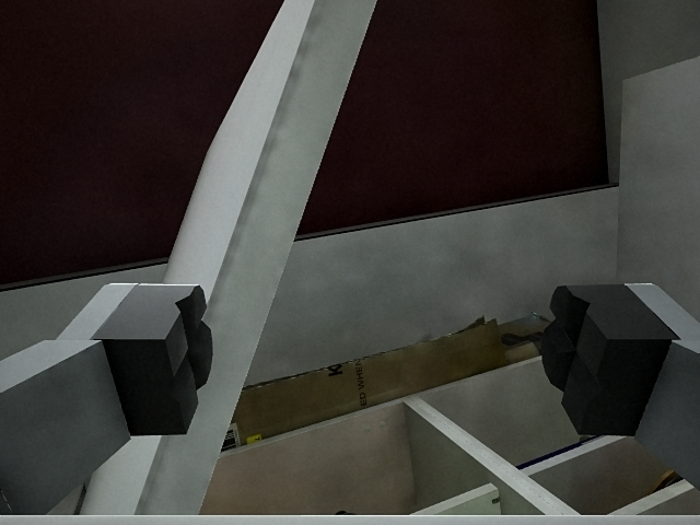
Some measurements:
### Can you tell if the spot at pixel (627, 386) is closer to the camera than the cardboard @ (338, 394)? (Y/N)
Y

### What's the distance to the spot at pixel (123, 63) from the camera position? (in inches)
50.0 in

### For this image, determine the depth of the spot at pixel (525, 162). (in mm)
1731 mm

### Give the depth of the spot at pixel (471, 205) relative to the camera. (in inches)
65.7 in

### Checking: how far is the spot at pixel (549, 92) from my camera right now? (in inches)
68.6 in

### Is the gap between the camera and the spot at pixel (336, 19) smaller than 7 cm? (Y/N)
N

